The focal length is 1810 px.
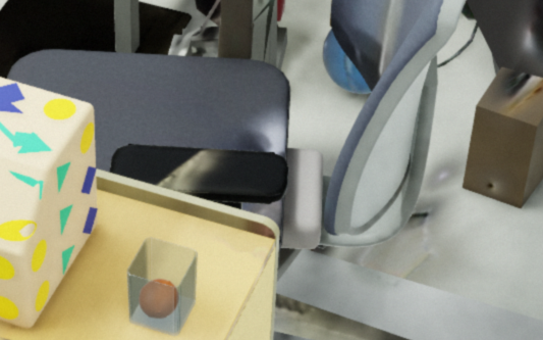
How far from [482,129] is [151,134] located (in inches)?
31.56

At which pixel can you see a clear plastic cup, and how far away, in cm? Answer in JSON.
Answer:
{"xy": [152, 314], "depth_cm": 189.5}

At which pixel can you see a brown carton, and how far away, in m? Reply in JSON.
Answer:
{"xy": [529, 104], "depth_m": 3.406}

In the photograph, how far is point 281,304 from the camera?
309.6 cm

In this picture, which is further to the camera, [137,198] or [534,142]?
[534,142]

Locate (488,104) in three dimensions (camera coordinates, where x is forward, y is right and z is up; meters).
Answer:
(3.402, 0.407, 0.122)

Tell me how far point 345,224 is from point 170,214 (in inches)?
24.51

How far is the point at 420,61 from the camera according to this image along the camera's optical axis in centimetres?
240.7

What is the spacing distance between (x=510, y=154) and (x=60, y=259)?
1.657m

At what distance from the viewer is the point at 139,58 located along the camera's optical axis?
119.28 inches

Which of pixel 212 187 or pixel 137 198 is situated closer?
pixel 137 198

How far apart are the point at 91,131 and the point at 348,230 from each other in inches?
31.26

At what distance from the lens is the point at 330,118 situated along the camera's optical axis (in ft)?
12.084

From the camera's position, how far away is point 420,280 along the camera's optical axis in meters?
3.365

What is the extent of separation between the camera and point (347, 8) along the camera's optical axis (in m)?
2.922

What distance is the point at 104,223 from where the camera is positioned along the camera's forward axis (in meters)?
2.026

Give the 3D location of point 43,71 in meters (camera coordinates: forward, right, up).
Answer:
(2.993, -0.379, 0.162)

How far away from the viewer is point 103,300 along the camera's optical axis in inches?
76.37

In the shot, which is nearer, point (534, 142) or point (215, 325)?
point (215, 325)

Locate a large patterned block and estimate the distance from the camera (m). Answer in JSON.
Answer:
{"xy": [11, 143], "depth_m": 1.850}
